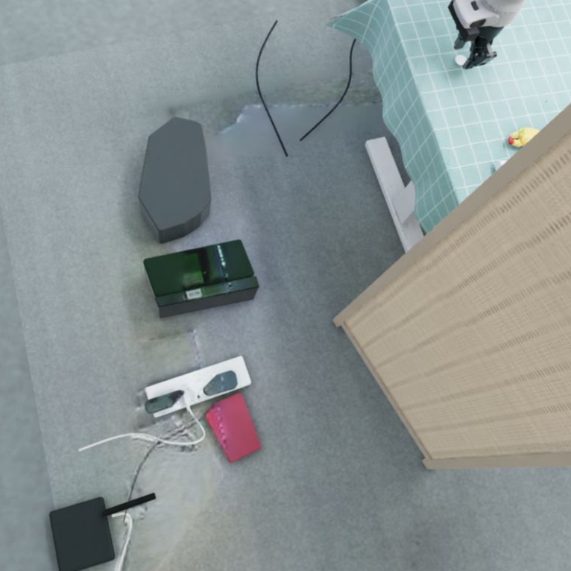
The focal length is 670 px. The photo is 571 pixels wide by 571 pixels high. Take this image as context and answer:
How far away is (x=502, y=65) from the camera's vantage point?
1.586 m

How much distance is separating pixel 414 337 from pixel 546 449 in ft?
1.309

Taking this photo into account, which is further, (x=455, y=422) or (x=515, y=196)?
(x=455, y=422)

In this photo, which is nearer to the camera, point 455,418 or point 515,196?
point 515,196

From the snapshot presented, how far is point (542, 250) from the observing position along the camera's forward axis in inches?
42.36

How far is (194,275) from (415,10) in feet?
3.061

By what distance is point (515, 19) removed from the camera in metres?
1.629

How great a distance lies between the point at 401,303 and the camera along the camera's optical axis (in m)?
1.638

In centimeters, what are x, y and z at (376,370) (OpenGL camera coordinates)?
(26.6, -24.8, -204.3)

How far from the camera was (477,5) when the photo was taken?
135.0cm

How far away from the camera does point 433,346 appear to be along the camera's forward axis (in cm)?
160.8

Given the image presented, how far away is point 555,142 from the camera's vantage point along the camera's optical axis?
3.008ft

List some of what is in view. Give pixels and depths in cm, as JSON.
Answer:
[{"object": "dark green case", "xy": [195, 270], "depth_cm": 196.7}, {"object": "dark grey block", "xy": [171, 170], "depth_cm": 205.9}, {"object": "router", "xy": [77, 547], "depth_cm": 183.7}, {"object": "red box", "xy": [238, 434], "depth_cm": 199.0}]

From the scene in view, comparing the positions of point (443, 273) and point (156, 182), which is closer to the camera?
point (443, 273)

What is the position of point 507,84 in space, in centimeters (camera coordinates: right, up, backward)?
(51.6, 46.9, -157.4)

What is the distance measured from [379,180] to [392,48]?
715mm

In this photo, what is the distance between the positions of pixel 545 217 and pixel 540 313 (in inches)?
8.19

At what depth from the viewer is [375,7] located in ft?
5.379
